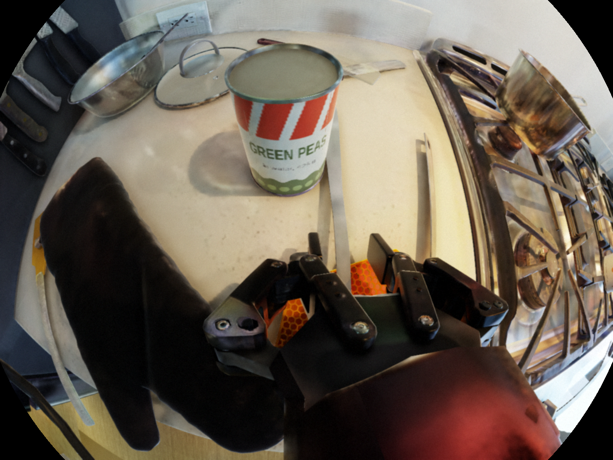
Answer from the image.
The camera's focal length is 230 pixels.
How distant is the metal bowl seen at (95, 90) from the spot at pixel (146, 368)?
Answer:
approx. 47 cm
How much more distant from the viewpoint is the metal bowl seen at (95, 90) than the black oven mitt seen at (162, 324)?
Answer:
approx. 11 cm
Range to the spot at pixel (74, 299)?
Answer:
approx. 13 cm
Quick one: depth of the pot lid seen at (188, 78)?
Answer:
approx. 25 cm
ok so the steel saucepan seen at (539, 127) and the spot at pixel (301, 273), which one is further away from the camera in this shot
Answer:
the steel saucepan seen at (539, 127)
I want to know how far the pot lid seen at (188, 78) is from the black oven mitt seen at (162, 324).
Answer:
approx. 31 cm
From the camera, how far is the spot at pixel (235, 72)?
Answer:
approx. 12 cm
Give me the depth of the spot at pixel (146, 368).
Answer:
approx. 13 cm
